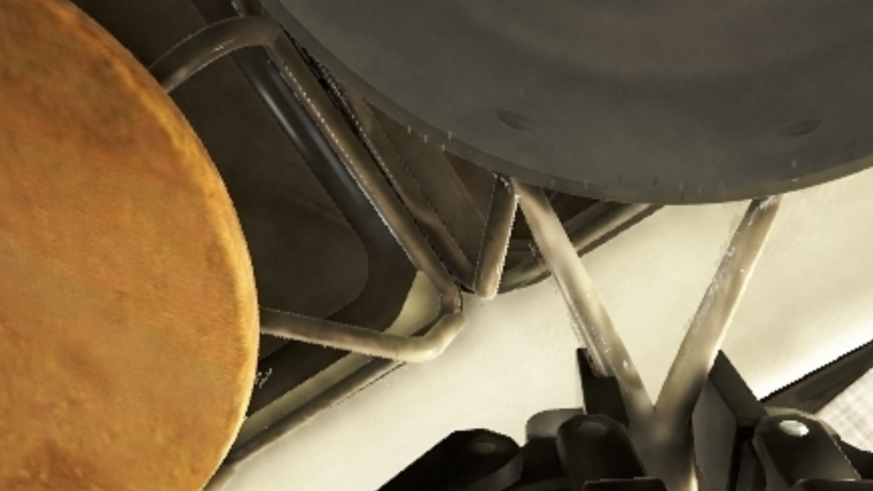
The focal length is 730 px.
<question>Going 33 mm along the direction the fingers point: short of the grate at (276, 39) still?
1. No
2. Yes</question>
<answer>2</answer>
<question>how do i move the hand so it points straight at the grate at (276, 39), left/right and up/down
1. 96 mm left; 76 mm down
2. 96 mm right; 76 mm up
3. 96 mm right; 76 mm down
4. 96 mm left; 76 mm up</question>
<answer>4</answer>
